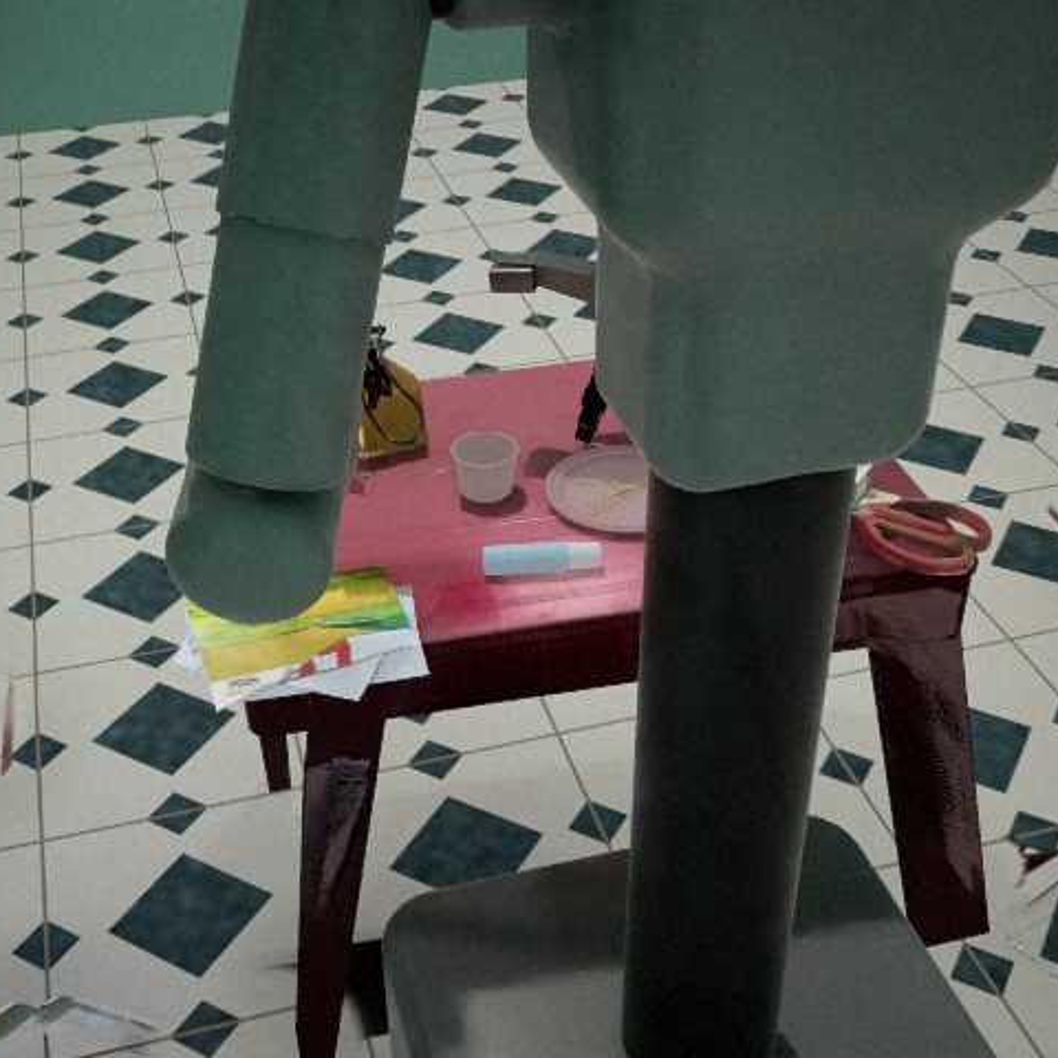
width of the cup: 0.05 m
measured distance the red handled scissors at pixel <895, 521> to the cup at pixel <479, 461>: 0.40 m
